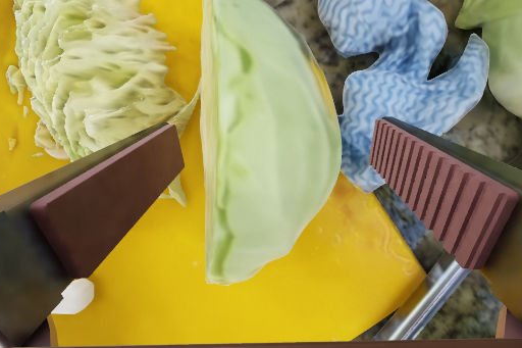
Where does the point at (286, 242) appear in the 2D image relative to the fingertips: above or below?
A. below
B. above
A. below
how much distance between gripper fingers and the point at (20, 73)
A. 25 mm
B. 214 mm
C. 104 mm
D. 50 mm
B. 214 mm
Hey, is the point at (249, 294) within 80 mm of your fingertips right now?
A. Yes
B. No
B. No
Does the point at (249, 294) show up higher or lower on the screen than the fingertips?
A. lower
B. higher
A. lower
